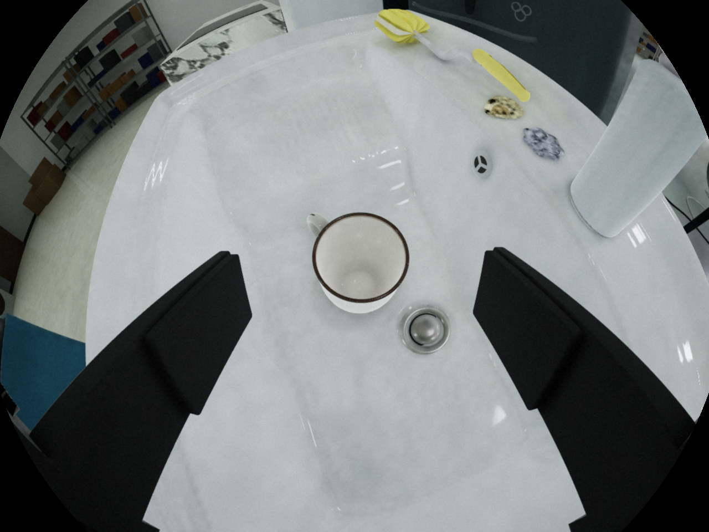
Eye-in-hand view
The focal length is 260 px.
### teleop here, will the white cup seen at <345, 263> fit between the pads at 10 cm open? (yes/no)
Yes.

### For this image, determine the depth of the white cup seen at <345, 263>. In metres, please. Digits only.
0.287

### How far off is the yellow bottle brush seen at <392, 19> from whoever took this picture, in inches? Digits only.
9.1

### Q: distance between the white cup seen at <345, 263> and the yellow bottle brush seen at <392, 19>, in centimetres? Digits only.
33.7

